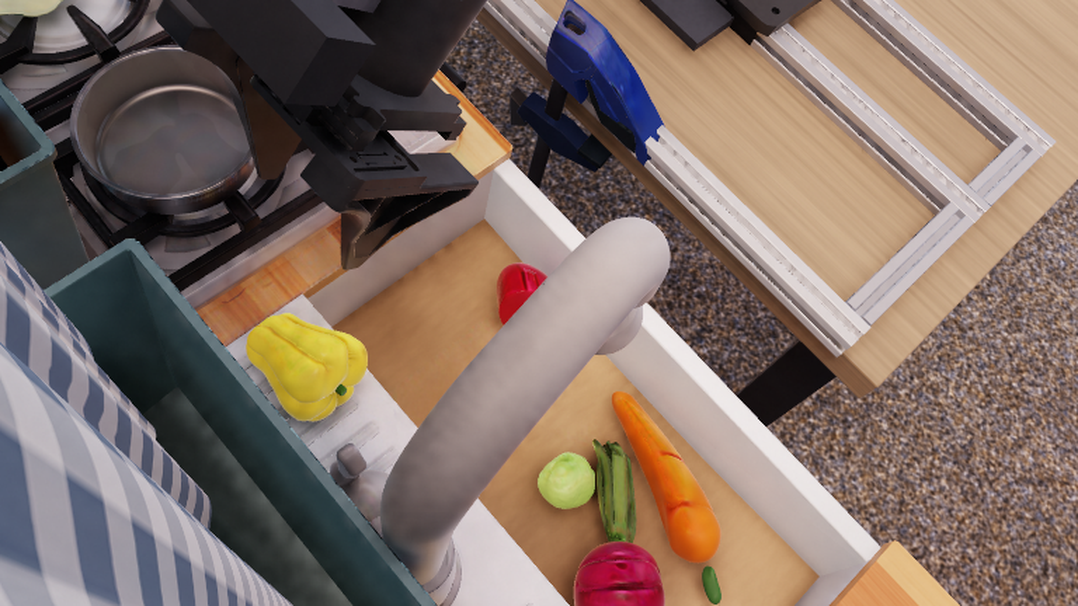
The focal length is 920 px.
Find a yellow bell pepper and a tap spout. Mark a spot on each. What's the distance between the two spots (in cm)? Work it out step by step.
Yellow bell pepper: at (319, 378), depth ≈ 45.3 cm
Tap spout: at (463, 439), depth ≈ 25.9 cm
Offset in the image plane ≈ 8.7 cm
Depth offset = 45.3 - 25.9 = 19.4 cm
Straight-line distance = √(offset in the image plane² + depth offset²) = √(8.7² + 19.4²) = 21.3 cm
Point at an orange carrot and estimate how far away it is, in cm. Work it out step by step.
Pixel: (661, 459)
Edge pixels: (641, 405), (706, 562)
Size in the image = √((706 - 641)² + (562 - 405)²) = 170 px
True size ≈ 10.4 cm
Distance from the camera = focal length · true size / size in the image = 920 · 10.4 / 170 = 56.3 cm
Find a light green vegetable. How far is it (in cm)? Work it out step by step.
Pixel: (559, 476)
Edge pixels: (548, 502), (587, 462)
Size in the image = √((587 - 548)² + (502 - 462)²) = 56 px
True size ≈ 3.4 cm
Distance from the camera = focal length · true size / size in the image = 920 · 3.4 / 56 = 55.9 cm
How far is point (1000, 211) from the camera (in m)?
0.62
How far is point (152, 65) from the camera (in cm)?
50.3
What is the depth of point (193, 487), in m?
0.24
